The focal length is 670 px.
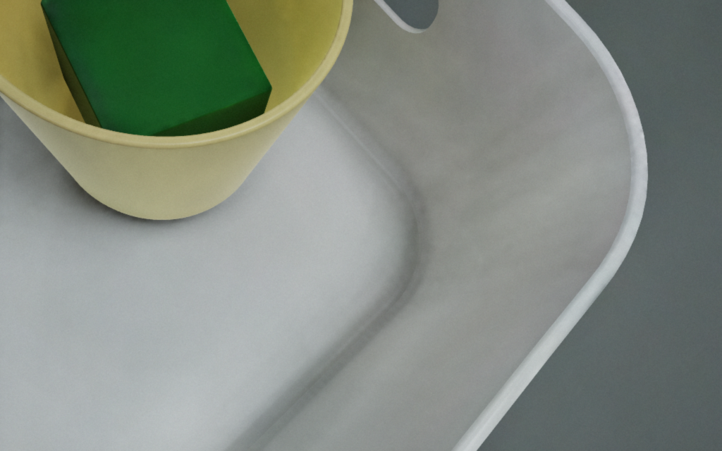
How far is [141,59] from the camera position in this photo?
0.154 metres

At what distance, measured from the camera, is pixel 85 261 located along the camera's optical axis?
0.192 metres

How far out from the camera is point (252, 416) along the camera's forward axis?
192 mm

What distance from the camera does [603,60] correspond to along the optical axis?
0.470 feet

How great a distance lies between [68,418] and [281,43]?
115 mm

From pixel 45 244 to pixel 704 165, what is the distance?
9.41 inches

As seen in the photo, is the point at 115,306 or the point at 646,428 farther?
the point at 646,428

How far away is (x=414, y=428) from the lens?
0.421ft

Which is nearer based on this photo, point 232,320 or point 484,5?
point 484,5

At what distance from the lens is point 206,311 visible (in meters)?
0.197

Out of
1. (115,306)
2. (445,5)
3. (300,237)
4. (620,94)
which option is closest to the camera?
(620,94)

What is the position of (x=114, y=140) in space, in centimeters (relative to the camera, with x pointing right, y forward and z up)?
(-4.3, 11.7, 1.5)

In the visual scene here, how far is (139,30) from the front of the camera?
0.156 metres

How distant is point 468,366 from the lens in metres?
0.135

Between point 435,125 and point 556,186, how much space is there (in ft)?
0.156

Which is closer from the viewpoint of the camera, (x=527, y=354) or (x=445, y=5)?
(x=527, y=354)

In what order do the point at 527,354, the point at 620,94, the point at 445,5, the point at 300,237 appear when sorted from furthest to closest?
the point at 300,237
the point at 445,5
the point at 620,94
the point at 527,354

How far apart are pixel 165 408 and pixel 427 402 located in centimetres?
8.7

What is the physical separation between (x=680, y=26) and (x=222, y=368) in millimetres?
233

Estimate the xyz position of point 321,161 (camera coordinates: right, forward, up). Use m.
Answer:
(-0.013, 0.220, 0.021)

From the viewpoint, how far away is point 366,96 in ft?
0.688

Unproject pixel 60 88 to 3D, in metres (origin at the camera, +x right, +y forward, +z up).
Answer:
(-0.084, 0.188, 0.038)

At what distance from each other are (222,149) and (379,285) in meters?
0.097
